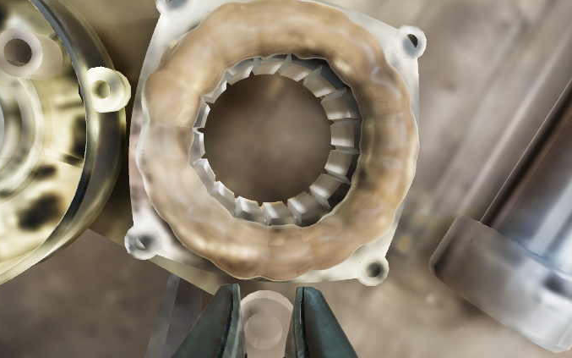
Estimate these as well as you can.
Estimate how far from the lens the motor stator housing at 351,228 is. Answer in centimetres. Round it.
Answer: About 14 centimetres from the camera.
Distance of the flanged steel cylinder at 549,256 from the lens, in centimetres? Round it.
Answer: Close to 16 centimetres.
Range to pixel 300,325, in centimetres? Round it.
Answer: About 8 centimetres from the camera.
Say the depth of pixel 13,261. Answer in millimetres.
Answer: It's roughly 147 millimetres from the lens.
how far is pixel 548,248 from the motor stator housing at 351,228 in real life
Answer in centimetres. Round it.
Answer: Best guess: 6 centimetres.
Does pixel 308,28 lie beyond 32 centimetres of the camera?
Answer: no
